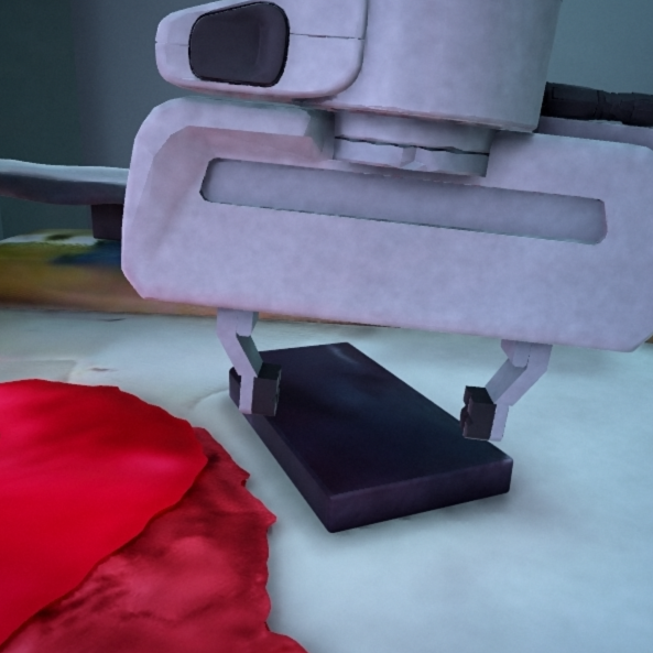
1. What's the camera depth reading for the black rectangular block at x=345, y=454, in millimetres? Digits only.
304
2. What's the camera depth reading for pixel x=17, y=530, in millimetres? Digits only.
251
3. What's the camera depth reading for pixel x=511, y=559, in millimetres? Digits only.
263
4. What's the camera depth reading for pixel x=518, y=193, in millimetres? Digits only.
229
